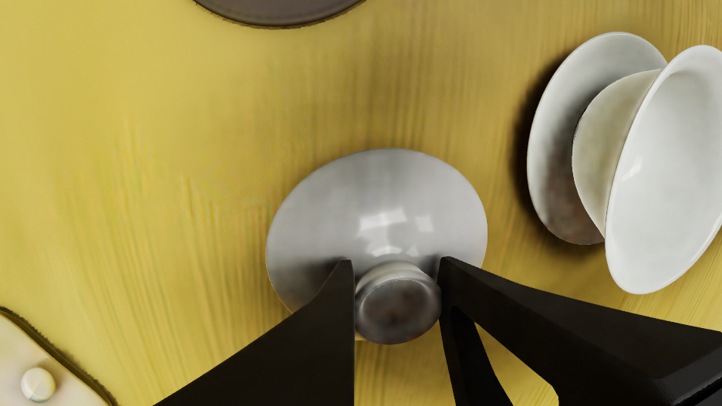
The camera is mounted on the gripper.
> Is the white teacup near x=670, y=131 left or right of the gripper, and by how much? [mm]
right: 125 millimeters
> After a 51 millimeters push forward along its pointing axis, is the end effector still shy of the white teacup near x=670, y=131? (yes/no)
no
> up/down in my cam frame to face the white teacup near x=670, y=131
up
